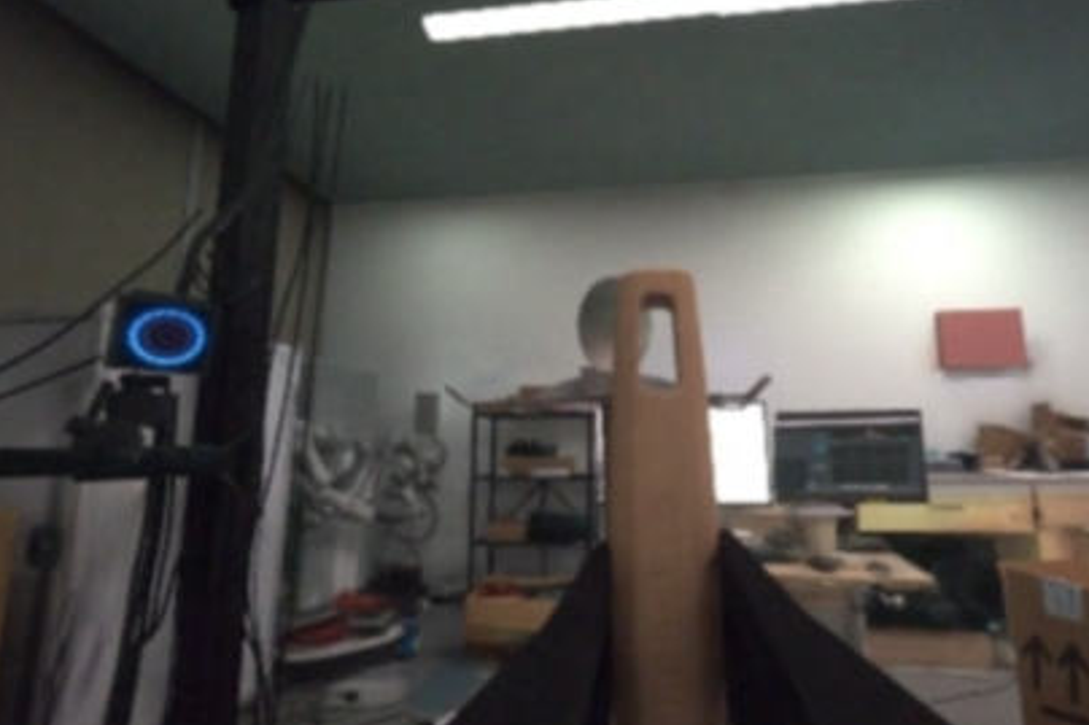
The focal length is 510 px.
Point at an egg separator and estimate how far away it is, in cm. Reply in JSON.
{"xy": [672, 661], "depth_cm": 9.6}
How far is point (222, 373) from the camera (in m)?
1.012
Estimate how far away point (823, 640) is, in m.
0.066
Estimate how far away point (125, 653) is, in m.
0.769
